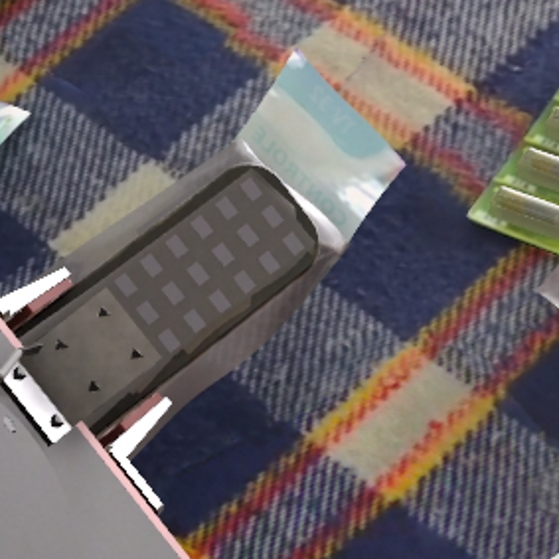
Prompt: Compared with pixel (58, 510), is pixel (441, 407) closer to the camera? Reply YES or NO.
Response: NO.

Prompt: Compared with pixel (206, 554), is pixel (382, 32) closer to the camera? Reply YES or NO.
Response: NO.

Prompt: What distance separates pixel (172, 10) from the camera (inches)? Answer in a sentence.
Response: The depth is 47.6 inches.

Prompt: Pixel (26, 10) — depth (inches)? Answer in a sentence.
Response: I'd estimate 48.0 inches.

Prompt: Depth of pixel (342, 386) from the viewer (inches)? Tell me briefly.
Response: 42.1 inches or so.

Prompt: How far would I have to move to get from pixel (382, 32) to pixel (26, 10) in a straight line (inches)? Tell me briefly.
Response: 5.8 inches

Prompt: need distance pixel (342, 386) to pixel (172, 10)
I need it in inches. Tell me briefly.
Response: Roughly 8.4 inches in a straight line.

